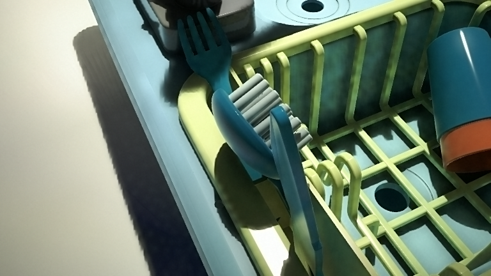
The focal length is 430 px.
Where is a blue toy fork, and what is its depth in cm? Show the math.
Location: (209, 66)
Edge pixels: (188, 63), (230, 46)
Apparent size = sqrt((230 - 188)**2 + (63 - 46)**2) = 45 px
True size ~ 2.1 cm
Depth = focal length * true size / apparent size = 430 * 2.1 / 45 = 20.1 cm
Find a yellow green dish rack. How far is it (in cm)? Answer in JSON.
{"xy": [335, 263], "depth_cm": 15.7}
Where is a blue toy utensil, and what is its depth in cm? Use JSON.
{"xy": [307, 234], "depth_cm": 12.0}
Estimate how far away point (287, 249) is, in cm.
14.0
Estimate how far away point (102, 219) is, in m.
0.27
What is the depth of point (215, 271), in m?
0.15
